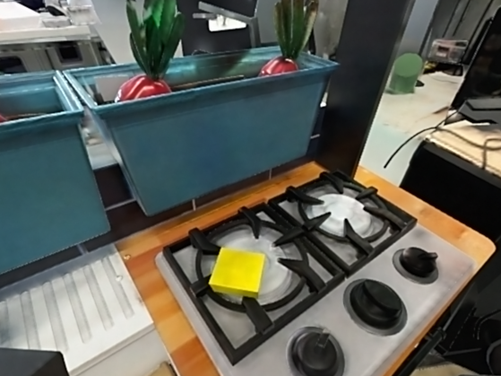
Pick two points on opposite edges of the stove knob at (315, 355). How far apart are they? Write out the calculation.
Real size ≈ 3.7 cm
Edge pixels: (294, 364), (336, 348)
Size in pixels = √((336 - 294)² + (364 - 348)²) = 45 px
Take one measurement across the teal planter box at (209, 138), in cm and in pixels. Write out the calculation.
Real size ≈ 15.2 cm
Edge pixels: (200, 54), (215, 190)
Size in pixels = √((215 - 200)² + (190 - 54)²) = 137 px
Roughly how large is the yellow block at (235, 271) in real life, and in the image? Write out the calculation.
Real size ≈ 4.1 cm
Edge pixels: (214, 268), (262, 276)
Size in pixels = √((262 - 214)² + (276 - 268)²) = 49 px
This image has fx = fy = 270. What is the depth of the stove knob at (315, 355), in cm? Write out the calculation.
Depth = focal length · real size / size in pixels = 270 · 3.7 / 45 = 22.2 cm
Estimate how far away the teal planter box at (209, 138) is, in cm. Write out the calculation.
Depth = focal length · real size / size in pixels = 270 · 15.2 / 137 = 30.0 cm
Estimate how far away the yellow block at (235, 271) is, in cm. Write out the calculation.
Depth = focal length · real size / size in pixels = 270 · 4.1 / 49 = 22.6 cm
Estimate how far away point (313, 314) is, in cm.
25.2
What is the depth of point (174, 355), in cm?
23.2
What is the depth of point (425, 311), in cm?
26.2
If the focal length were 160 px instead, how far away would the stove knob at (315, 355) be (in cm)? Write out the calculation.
Depth = focal length · real size / size in pixels = 160 · 3.7 / 45 = 13.2 cm
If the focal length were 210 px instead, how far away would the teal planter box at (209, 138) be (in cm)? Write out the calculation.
Depth = focal length · real size / size in pixels = 210 · 15.2 / 137 = 23.3 cm
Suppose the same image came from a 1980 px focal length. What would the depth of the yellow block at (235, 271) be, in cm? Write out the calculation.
Depth = focal length · real size / size in pixels = 1980 · 4.1 / 49 = 165.7 cm
